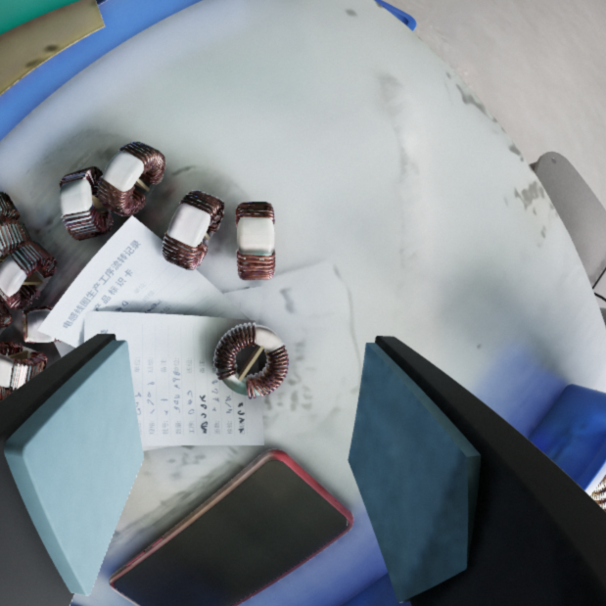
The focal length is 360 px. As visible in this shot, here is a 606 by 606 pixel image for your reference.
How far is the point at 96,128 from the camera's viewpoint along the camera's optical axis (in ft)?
0.544

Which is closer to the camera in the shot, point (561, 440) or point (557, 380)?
point (561, 440)

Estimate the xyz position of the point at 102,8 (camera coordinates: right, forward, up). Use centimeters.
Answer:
(-9.5, 12.6, 16.8)

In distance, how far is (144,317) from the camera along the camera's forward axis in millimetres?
154

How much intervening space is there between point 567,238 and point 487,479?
10.37 inches

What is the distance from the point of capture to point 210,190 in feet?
0.582

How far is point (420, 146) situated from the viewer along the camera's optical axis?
194 millimetres

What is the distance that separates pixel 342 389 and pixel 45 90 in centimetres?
25.4

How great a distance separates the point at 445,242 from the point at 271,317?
0.363 feet

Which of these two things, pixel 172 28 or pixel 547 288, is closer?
pixel 172 28

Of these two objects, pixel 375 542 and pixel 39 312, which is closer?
pixel 39 312

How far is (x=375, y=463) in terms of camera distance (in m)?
0.058

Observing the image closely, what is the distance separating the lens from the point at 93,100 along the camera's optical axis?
0.539 feet

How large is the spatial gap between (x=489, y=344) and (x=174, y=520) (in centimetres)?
22.8

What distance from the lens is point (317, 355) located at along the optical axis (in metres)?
0.188

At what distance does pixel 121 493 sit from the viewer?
52 mm

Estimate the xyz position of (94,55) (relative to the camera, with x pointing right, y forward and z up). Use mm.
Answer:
(-114, 156, 160)

